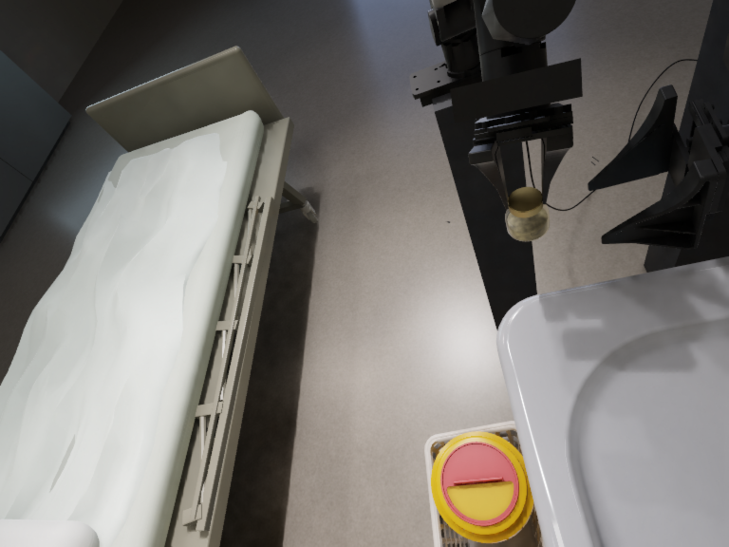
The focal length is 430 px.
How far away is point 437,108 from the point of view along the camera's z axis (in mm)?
763

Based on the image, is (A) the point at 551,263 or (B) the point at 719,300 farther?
(A) the point at 551,263

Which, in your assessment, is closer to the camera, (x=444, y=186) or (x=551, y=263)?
(x=551, y=263)

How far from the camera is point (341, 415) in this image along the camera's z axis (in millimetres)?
1527

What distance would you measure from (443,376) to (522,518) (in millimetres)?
970

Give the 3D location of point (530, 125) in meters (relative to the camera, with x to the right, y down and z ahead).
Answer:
(0.142, -0.127, 0.369)

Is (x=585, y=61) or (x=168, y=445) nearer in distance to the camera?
(x=168, y=445)

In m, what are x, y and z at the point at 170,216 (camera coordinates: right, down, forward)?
(-0.696, -0.206, 1.544)

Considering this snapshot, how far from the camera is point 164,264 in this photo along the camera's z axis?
142.3cm

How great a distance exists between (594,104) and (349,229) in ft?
3.917

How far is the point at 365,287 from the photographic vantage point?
1789mm

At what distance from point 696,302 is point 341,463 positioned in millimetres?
1243

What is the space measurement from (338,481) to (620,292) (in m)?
1.208

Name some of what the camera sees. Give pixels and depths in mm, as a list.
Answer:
- bottle (530, 228): 481 mm

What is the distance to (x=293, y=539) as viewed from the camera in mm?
1362

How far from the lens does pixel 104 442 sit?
1086mm

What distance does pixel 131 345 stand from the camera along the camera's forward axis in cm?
123.7

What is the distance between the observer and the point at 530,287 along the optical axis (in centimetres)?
124.7
